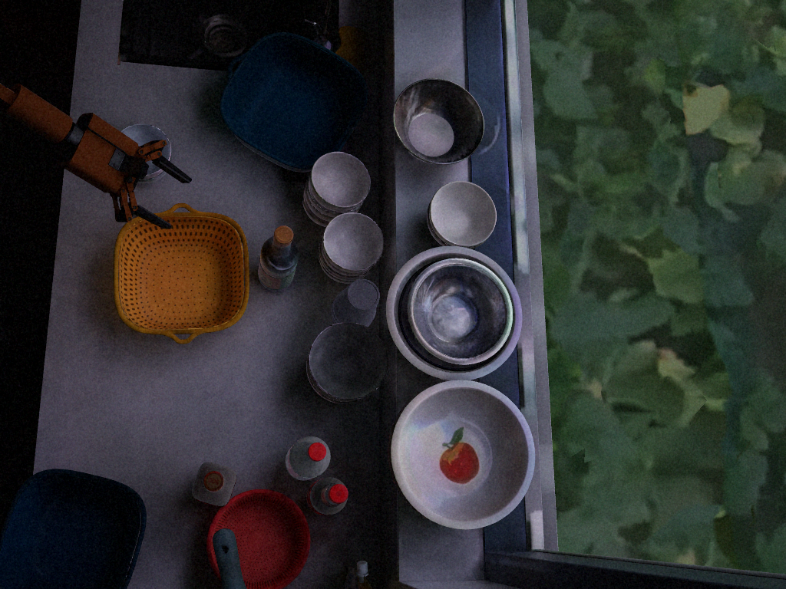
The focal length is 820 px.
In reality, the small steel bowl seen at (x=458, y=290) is 0.2 m wide.
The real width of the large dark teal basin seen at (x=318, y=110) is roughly 0.3 m.
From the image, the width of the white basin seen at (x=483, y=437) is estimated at 0.2 m.
